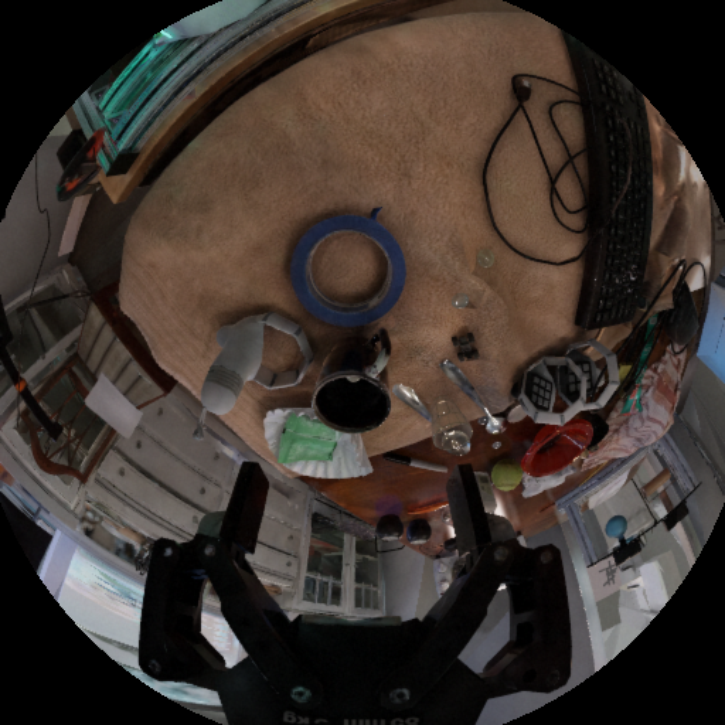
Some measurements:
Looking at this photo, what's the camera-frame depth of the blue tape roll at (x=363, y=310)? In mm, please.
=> The blue tape roll at (x=363, y=310) has a depth from the camera of 254 millimetres.
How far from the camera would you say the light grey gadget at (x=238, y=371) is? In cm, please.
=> The distance from the camera to the light grey gadget at (x=238, y=371) is 22.3 centimetres.
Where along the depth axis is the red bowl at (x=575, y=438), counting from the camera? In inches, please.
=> In camera coordinates, the red bowl at (x=575, y=438) has a depth of 15.2 inches.
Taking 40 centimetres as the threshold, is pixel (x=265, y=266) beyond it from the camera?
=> No.
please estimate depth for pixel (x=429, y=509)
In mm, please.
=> Along the camera's viewing axis, pixel (x=429, y=509) is 541 millimetres out.
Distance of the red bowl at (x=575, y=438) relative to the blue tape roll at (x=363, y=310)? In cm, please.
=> Taking depth into account, the blue tape roll at (x=363, y=310) and the red bowl at (x=575, y=438) are 47.2 centimetres apart.
